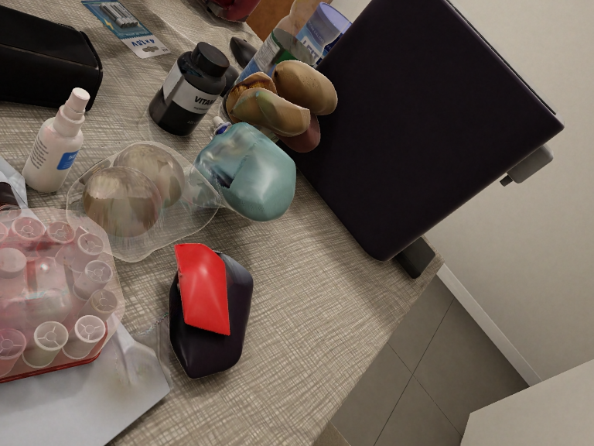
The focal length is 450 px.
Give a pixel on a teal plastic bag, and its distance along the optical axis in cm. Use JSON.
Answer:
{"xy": [264, 197], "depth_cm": 48.7}

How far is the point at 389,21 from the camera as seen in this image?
2.118ft

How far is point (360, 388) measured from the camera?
1679mm

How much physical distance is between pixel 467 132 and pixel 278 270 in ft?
1.07

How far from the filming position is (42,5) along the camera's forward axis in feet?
2.02

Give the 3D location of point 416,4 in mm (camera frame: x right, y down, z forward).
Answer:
(165, -302, 622)

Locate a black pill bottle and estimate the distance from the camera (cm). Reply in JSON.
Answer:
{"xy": [174, 108], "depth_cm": 59.3}

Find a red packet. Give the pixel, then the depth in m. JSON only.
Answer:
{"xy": [206, 310], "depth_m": 0.416}

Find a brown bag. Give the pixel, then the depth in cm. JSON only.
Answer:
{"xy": [295, 102], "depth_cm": 63.0}

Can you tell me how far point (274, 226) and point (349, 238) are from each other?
0.17 metres

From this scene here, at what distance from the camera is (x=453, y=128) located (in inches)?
25.07

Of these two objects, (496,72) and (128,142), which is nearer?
(128,142)

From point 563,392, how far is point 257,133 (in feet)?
4.96

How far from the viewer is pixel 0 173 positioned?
401 mm

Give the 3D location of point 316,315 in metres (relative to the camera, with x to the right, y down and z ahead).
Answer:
(0.026, 0.120, 0.586)

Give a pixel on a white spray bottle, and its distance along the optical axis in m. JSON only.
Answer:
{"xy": [50, 145], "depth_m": 0.399}

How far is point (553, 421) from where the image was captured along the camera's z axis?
141.6 centimetres

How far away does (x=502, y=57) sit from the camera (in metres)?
0.60

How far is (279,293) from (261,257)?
53 millimetres

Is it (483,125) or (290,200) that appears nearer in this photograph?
(290,200)

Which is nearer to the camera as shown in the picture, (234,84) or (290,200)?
(290,200)

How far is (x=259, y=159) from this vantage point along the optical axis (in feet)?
1.69
